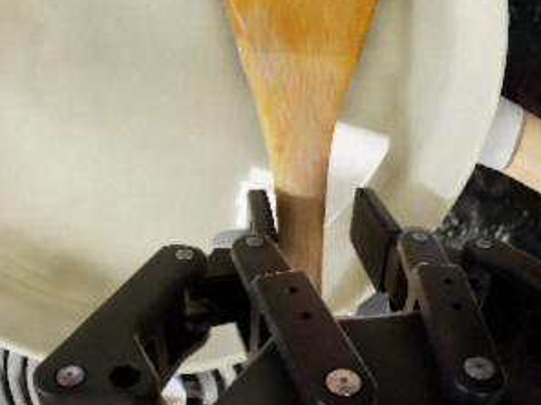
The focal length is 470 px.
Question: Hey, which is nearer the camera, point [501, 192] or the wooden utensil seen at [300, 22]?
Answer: wooden utensil seen at [300, 22]

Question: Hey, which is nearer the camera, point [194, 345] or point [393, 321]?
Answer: point [393, 321]

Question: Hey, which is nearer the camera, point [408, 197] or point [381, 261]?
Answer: point [381, 261]

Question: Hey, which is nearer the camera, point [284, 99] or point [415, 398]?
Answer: point [415, 398]

